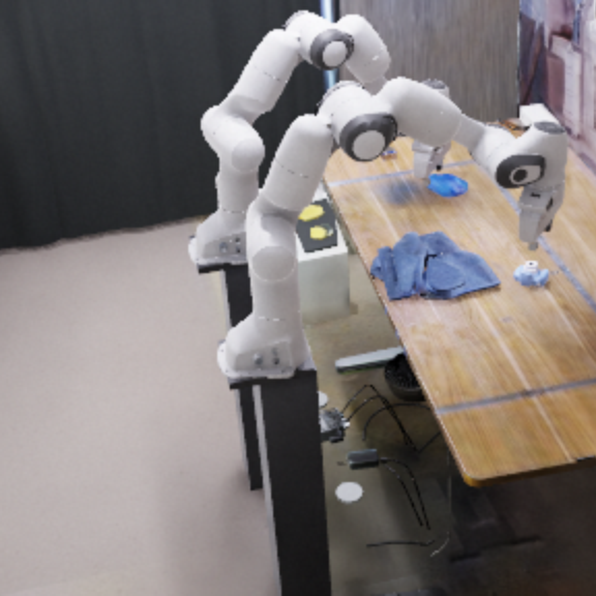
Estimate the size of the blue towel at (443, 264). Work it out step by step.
Real span: about 29.8 cm
Edge pixels: (370, 268), (488, 263)
Span in pixels = sqrt((488 - 370)^2 + (268 - 263)^2) = 118 px
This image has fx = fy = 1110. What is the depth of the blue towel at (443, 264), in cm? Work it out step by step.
Depth = focal length * real span / span in pixels = 1110 * 29.8 / 118 = 280.3 cm
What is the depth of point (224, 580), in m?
3.25
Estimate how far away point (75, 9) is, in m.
4.28
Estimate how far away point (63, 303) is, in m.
4.51
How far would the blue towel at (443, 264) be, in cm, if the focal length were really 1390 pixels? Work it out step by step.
Depth = focal length * real span / span in pixels = 1390 * 29.8 / 118 = 351.0 cm
